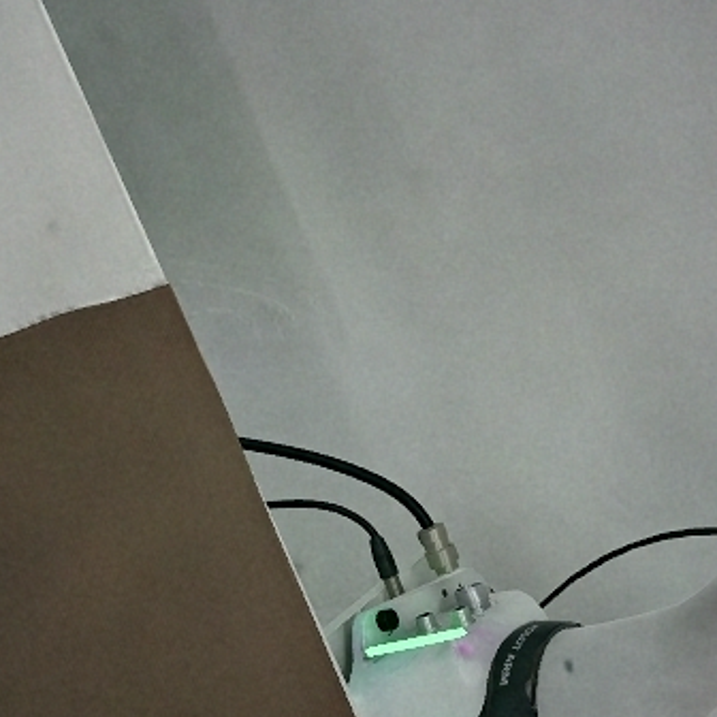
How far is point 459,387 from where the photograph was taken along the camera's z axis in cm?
122.9

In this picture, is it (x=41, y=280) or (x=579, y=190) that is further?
(x=579, y=190)

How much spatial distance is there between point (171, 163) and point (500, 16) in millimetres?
460

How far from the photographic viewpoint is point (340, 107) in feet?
4.007

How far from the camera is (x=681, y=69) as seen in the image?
102.2 centimetres

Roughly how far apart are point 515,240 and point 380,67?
0.230m

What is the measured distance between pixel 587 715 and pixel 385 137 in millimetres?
725

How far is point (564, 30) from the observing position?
3.511 ft

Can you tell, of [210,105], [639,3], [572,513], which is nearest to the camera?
[639,3]

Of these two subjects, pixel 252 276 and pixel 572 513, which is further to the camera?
pixel 252 276

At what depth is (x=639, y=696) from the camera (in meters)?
0.612

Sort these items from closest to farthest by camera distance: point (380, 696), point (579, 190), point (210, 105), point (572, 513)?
point (380, 696) → point (579, 190) → point (572, 513) → point (210, 105)

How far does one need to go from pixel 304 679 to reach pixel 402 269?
700mm

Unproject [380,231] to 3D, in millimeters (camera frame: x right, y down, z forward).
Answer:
(24, -138, 1233)

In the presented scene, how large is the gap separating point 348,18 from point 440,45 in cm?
11.2

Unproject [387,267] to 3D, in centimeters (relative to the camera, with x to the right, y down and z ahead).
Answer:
(3.2, -9.9, 124.0)

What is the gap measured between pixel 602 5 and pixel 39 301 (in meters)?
0.699

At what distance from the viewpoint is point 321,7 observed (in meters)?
1.203

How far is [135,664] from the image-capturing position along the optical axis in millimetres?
509

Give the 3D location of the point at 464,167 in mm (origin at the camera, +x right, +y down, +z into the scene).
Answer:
(108, -195, 1160)

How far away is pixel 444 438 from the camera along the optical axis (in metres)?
1.256

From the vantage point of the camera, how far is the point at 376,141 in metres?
1.208
